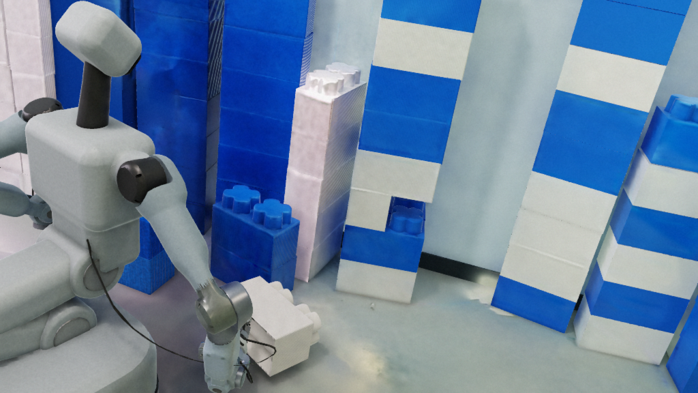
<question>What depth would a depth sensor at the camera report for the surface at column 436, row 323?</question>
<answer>Its depth is about 2.28 metres.</answer>
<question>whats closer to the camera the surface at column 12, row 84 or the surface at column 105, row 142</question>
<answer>The nearer one is the surface at column 105, row 142.</answer>
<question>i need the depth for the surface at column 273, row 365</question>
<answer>It's 1.84 metres away.</answer>
